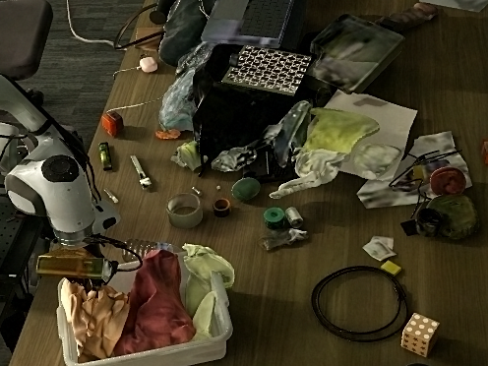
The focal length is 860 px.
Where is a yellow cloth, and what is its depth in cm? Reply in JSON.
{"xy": [333, 129], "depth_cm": 220.2}
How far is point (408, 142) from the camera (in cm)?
225.1
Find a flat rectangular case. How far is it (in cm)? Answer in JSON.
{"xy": [374, 46], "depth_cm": 241.8}
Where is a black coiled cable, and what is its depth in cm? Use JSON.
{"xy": [399, 298], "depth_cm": 188.9}
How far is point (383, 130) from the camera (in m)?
2.25
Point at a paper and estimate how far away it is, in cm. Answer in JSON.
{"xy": [381, 191], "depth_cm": 213.7}
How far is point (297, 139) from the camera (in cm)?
222.7
